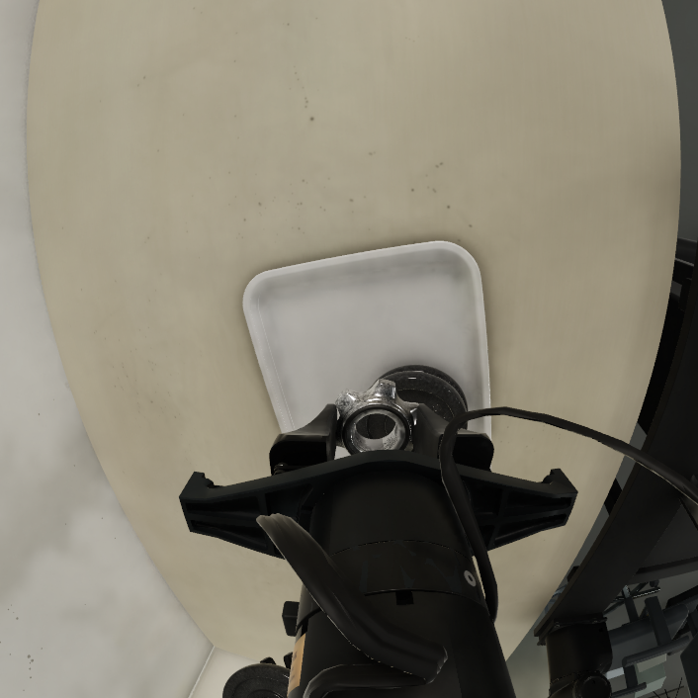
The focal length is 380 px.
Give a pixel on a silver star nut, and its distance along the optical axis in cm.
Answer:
[357, 404], 20.0 cm

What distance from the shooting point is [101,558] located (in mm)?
460

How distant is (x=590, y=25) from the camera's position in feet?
0.565

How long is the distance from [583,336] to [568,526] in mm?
244

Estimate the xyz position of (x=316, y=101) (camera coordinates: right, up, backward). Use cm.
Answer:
(-2.6, 19.2, -24.7)

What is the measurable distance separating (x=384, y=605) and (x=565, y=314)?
277mm

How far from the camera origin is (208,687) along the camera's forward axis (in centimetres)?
62.9

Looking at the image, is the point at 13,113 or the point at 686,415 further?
the point at 13,113

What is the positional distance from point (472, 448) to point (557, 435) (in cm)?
22.7

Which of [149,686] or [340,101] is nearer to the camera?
[340,101]

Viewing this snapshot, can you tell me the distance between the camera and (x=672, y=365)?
242 mm

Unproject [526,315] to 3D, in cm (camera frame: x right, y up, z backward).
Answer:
(14.4, 2.7, -28.1)

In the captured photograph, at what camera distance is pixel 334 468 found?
0.418ft

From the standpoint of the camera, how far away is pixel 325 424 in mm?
181

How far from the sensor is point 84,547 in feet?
1.409

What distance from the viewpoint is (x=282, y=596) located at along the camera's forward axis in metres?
0.525

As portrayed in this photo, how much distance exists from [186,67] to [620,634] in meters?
2.211

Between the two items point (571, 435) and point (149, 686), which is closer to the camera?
point (571, 435)
